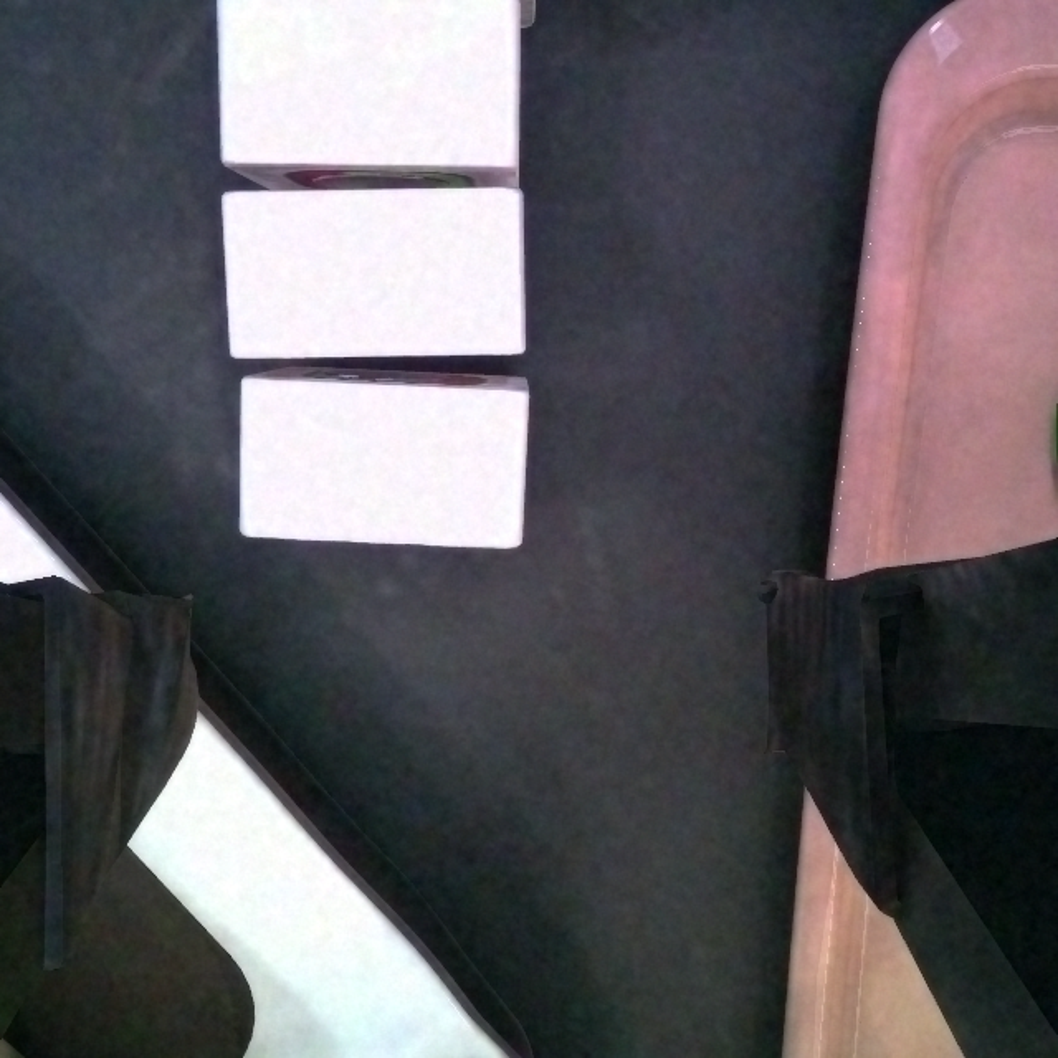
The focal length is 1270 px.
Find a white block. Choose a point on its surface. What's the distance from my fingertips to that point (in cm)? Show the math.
Where the fingertips would meet: pixel (487, 637), depth: about 10.9 cm
White block: pixel (334, 253), depth: about 15.5 cm
Ahead = object depth - fingertip depth = 15.5 - 10.9 = 4.6 cm
Right of the fingertips: about -2.0 cm
Down from the fingertips: about -4.3 cm
Distance = sqrt(ahead^2 + right^2 + down^2) = sqrt(4.6^2 + (-2.0)^2 + (-4.3)^2) = 6.6 cm
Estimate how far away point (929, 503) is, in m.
0.198
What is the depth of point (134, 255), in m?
0.193
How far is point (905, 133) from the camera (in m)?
0.178
